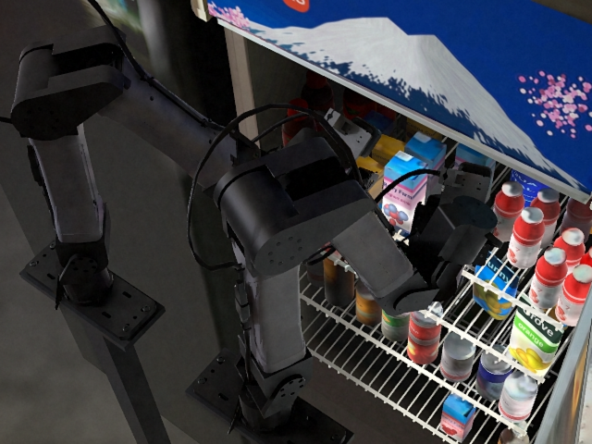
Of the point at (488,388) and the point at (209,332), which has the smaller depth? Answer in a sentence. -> I'd say the point at (488,388).
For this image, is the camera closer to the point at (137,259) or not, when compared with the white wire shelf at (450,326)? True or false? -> False
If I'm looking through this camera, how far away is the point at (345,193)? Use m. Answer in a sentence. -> It's roughly 0.84 meters from the lens.
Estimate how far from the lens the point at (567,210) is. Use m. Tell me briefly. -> 1.24 meters.
